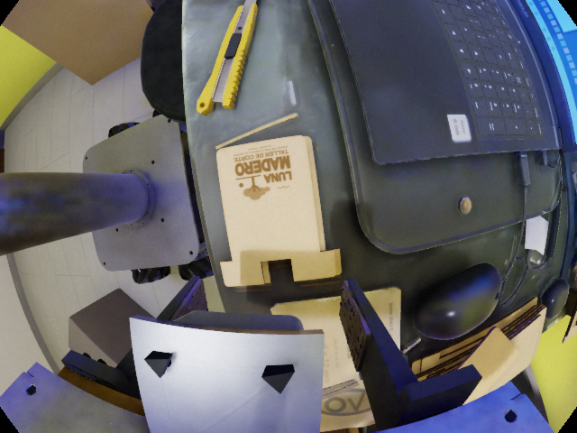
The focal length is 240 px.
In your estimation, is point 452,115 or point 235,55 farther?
point 235,55

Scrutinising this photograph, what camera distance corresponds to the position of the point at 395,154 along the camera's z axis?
13.9 centimetres

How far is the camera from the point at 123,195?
21.40 inches

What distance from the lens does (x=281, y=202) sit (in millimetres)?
169

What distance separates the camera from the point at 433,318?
0.158 metres

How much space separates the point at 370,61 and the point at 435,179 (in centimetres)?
9.6

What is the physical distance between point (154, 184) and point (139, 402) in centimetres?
74.9

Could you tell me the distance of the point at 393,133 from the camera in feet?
0.449

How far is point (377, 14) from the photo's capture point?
0.408ft

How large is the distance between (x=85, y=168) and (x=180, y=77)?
609 mm

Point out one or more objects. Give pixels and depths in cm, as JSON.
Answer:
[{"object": "yellow utility knife", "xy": [215, 87], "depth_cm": 15.9}, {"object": "black computer mouse", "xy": [483, 288], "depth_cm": 14.7}, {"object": "white paper scrap", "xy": [535, 236], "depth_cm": 14.8}]

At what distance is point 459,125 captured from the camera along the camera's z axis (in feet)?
0.434

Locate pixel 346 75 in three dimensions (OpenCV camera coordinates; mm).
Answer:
(42, -101, 147)

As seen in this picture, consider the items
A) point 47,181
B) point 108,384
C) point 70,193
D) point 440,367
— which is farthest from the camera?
point 70,193

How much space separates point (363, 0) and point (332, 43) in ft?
0.161

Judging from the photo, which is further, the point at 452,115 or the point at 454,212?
the point at 454,212

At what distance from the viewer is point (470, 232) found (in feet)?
0.506

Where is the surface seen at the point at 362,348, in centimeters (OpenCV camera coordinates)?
(3.0, 5.3, 8.3)
